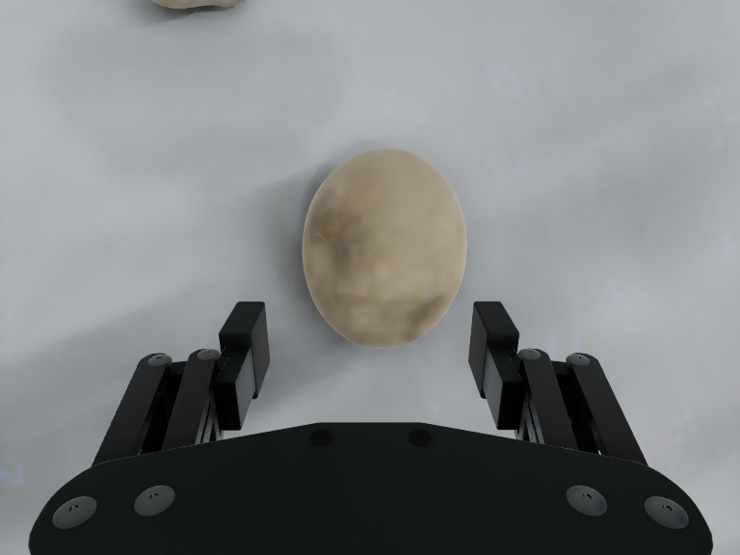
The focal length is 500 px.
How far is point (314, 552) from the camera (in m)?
0.06
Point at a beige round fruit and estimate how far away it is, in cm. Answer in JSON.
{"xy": [411, 264], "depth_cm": 14.0}
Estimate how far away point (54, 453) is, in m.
0.17
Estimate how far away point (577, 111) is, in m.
0.21
